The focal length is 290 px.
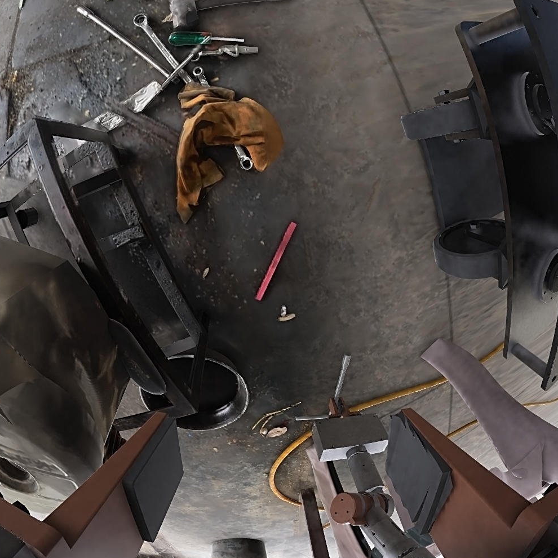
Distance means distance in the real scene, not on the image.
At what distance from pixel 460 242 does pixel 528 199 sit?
232 millimetres

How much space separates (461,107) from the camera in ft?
1.003

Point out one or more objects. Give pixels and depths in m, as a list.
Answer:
- black metal engine stand (57,197): 0.230 m
- yellow hose (367,404): 0.711 m
- orange rag (219,123): 0.420 m

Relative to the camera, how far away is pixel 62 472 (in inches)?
4.63

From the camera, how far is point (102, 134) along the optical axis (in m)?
0.358

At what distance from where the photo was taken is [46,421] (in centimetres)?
12.0

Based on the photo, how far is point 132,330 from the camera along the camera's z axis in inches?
11.53

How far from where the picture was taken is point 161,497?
0.063 m

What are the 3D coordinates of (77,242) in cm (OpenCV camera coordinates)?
(-21.0, -3.4, 25.0)

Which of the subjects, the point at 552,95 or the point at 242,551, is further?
the point at 242,551

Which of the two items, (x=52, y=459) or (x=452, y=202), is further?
(x=452, y=202)

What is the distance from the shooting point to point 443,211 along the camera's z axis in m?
0.539

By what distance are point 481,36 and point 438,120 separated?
173 mm

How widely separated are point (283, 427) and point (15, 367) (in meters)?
0.689

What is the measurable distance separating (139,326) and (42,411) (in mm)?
183

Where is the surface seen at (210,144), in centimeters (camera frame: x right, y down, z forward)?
(-11.8, -22.9, 44.9)

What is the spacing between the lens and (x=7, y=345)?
0.432 ft

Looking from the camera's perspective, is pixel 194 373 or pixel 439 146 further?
pixel 439 146
